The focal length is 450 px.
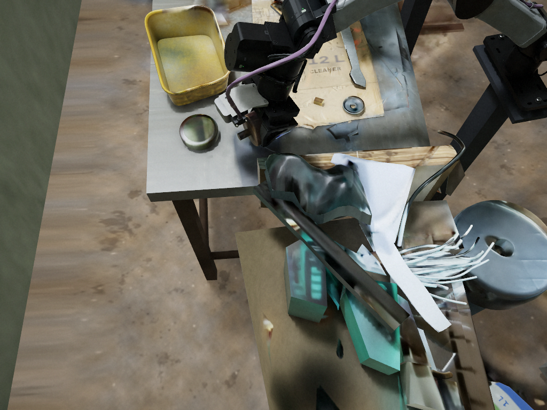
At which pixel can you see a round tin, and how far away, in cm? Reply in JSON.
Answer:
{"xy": [200, 131], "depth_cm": 90.6}

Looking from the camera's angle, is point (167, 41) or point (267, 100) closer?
point (267, 100)

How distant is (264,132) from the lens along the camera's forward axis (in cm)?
80.2

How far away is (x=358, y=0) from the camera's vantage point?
2.112 ft

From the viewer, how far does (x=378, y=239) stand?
30.66 inches

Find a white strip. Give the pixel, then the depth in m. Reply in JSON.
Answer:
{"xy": [397, 266], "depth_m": 0.771}

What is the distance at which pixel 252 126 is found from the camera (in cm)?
83.1

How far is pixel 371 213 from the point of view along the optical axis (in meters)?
0.765

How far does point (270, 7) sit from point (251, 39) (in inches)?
18.82

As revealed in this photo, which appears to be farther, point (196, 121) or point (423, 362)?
point (196, 121)

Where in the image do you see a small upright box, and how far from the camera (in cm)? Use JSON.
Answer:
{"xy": [306, 266], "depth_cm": 72.0}

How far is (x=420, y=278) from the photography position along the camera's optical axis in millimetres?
794

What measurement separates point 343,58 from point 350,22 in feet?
1.148

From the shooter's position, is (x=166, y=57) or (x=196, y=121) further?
(x=166, y=57)

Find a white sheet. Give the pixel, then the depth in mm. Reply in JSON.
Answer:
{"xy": [393, 194], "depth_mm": 786}

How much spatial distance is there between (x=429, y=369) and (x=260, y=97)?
523 millimetres

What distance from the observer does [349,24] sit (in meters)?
0.676

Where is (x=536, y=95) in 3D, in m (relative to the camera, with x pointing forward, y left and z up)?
(0.927, -0.536, 0.224)

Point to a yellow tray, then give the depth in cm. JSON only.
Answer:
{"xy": [200, 77], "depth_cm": 98.7}

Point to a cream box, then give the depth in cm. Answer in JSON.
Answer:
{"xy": [416, 392], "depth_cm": 70.1}

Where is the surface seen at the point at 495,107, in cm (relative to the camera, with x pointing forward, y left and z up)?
(103.2, -50.5, 22.2)

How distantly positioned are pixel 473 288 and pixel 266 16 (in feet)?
2.783

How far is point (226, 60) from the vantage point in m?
0.717
